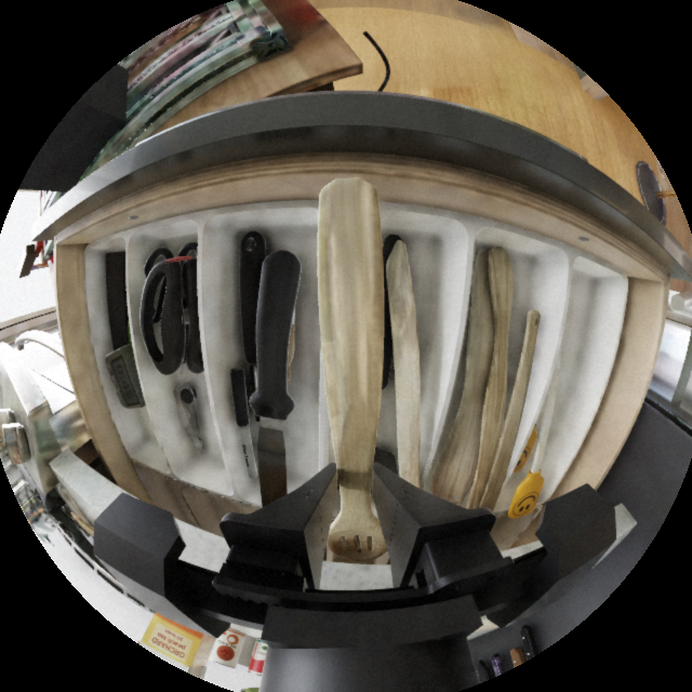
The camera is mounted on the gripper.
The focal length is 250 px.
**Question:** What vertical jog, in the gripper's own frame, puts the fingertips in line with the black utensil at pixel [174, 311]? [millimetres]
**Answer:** It's 89 mm up.

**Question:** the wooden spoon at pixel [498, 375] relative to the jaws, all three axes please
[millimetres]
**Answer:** Estimate: 119 mm to the right, 36 mm up and 53 mm forward.

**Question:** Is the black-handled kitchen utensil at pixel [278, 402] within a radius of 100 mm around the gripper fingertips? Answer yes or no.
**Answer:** yes

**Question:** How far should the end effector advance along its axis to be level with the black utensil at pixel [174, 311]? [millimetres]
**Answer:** Still 50 mm.

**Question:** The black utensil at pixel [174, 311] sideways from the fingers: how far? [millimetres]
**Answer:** For the black utensil at pixel [174, 311]: 142 mm to the left.

